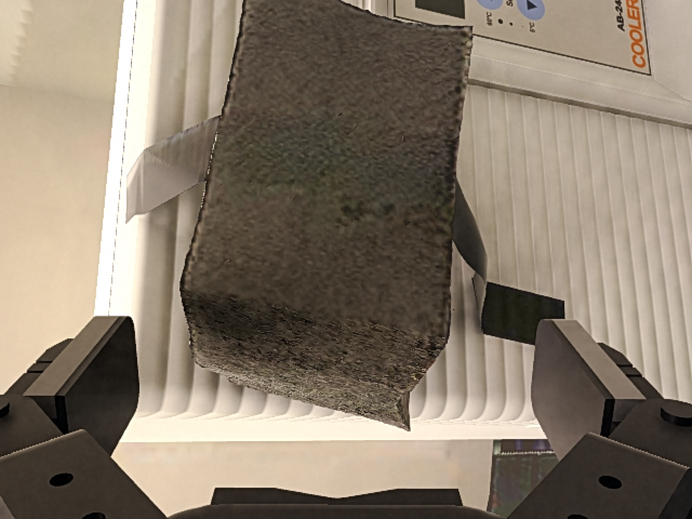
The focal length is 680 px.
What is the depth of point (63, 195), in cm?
106.7
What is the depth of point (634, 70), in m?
0.30
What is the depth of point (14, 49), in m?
0.90
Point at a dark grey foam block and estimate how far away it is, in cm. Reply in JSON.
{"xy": [269, 304], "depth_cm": 15.0}
